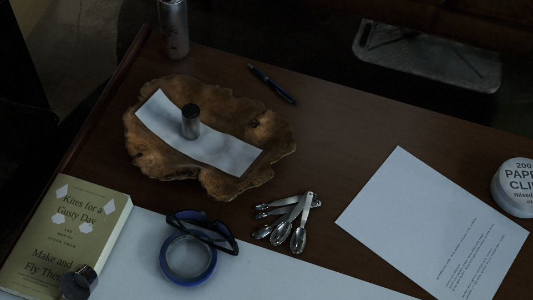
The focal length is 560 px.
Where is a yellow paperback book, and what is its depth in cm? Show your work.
Location: (69, 240)
Endpoints: (27, 224), (104, 262)
Size in the image = sqrt((104 - 27)**2 + (262 - 224)**2) = 86 px
Physical size ~ 14.3 cm
Distance from the camera = focal length * physical size / size in the image = 560 * 14.3 / 86 = 93.1 cm
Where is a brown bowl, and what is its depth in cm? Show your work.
Location: (260, 124)
Endpoints: (127, 111), (274, 162)
Size in the image = sqrt((274 - 127)**2 + (162 - 111)**2) = 156 px
Physical size ~ 29.0 cm
Distance from the camera = focal length * physical size / size in the image = 560 * 29.0 / 156 = 104.1 cm
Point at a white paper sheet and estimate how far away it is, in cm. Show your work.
Location: (430, 214)
Endpoints: (368, 181), (502, 279)
Size in the image = sqrt((502 - 368)**2 + (279 - 181)**2) = 166 px
Physical size ~ 27.8 cm
Distance from the camera = focal length * physical size / size in the image = 560 * 27.8 / 166 = 93.8 cm
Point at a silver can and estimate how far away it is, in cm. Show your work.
Location: (170, 30)
Endpoints: (159, 22), (187, 21)
Size in the image = sqrt((187 - 159)**2 + (22 - 21)**2) = 28 px
Physical size ~ 5.6 cm
Distance from the camera = focal length * physical size / size in the image = 560 * 5.6 / 28 = 112.0 cm
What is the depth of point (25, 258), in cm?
88.4
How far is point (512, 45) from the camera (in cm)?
152.1
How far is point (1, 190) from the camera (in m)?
1.287
